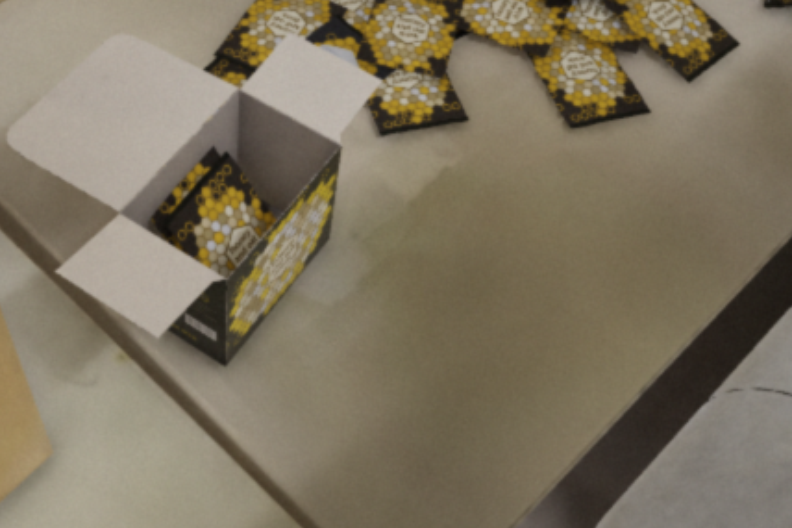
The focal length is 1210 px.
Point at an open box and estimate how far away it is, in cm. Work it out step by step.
Pixel: (102, 100)
Opposite edges: (48, 93), (328, 239)
Apparent span = sqrt((328 - 48)**2 + (239 - 93)**2) = 316 px
Real span ~ 22.7 cm
Distance from the camera = focal length * real span / apparent span = 1210 * 22.7 / 316 = 86.9 cm
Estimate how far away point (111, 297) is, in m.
0.730
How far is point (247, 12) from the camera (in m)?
1.047
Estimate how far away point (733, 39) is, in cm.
106.0
